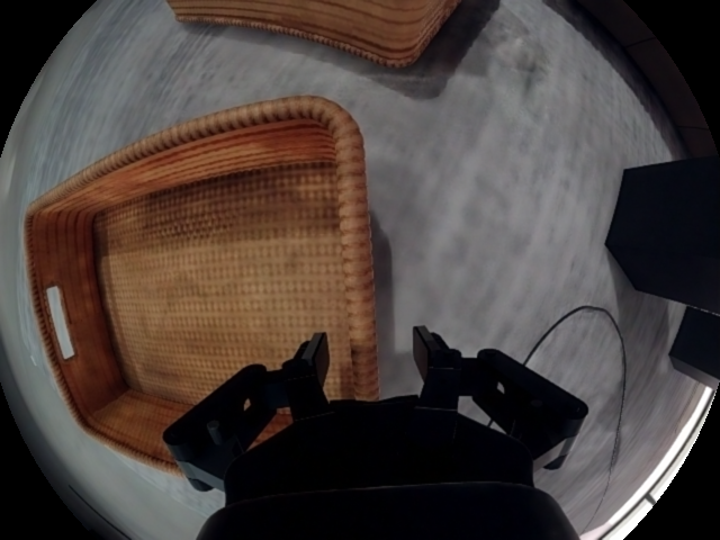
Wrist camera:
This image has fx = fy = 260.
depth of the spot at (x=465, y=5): 20 centimeters
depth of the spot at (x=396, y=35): 17 centimeters
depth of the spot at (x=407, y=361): 26 centimeters
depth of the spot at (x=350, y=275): 12 centimeters
